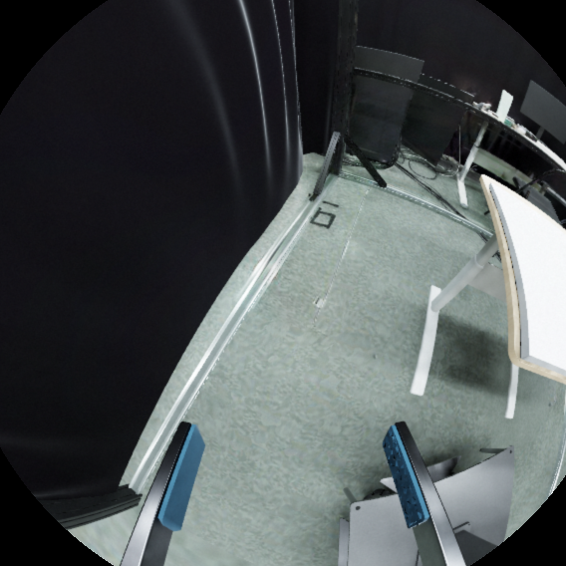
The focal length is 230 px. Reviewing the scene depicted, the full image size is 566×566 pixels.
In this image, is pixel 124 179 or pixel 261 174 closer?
pixel 124 179

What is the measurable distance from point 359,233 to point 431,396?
2.813 ft

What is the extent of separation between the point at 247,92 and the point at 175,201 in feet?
1.386

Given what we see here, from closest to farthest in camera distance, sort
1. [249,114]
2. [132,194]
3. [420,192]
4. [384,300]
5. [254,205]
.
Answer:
[132,194] < [249,114] < [254,205] < [384,300] < [420,192]

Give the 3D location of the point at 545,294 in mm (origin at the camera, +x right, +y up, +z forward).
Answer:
(502, -24, 234)

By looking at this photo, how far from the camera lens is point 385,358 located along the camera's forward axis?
2.681ft

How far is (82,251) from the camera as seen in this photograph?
32.1 cm

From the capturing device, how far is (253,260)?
1.093 metres

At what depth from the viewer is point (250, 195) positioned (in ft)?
2.709

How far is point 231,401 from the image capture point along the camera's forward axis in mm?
773

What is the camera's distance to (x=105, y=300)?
16.50 inches

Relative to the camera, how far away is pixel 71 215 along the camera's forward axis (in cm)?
27.3

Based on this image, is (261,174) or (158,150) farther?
(261,174)

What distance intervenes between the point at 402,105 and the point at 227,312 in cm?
157.0

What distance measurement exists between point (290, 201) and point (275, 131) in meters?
0.531

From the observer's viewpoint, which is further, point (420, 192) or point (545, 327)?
point (420, 192)

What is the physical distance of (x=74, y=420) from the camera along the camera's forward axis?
0.330 metres

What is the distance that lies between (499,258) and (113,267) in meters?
1.858

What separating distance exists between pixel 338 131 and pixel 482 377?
1.496m

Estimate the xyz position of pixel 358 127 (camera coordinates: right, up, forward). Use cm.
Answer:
(51.2, 108.3, 129.2)

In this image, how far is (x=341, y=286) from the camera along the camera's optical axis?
99.4 cm

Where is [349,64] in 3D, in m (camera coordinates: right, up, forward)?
(0.313, 1.081, 0.744)

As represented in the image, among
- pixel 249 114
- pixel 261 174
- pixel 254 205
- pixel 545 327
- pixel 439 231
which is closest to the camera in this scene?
pixel 545 327
